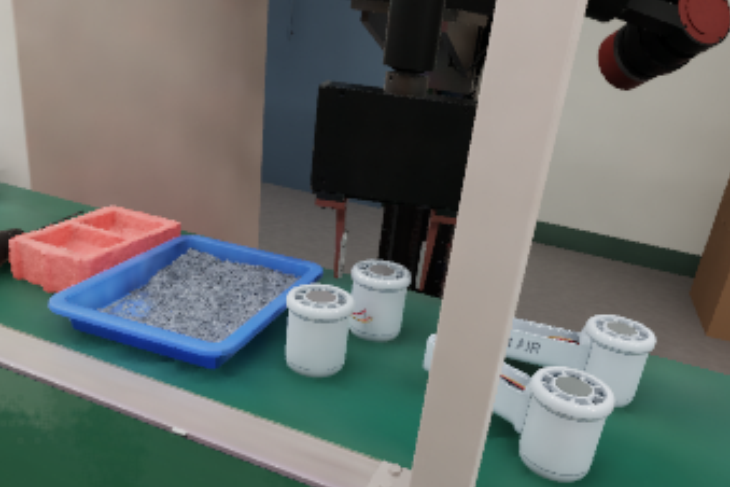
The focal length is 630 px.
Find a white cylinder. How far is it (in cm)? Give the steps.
Position in the image: (369, 279)
Opposite edges: (378, 342), (381, 260)
Size in the image = sqrt((381 - 378)**2 + (342 - 260)**2) = 82 px
Physical size ~ 7.7 cm
Depth = focal length * physical size / size in the image = 630 * 7.7 / 82 = 59.2 cm
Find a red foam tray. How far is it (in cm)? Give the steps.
Position in the image: (37, 257)
Opposite edges: (13, 272), (174, 219)
Size in the image = sqrt((174 - 13)**2 + (272 - 219)**2) = 169 px
Physical size ~ 17.1 cm
Depth = focal length * physical size / size in the image = 630 * 17.1 / 169 = 63.7 cm
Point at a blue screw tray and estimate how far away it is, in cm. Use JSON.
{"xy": [85, 296], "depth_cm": 56.4}
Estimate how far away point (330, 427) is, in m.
0.47
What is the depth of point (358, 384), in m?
0.52
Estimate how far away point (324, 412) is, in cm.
48.2
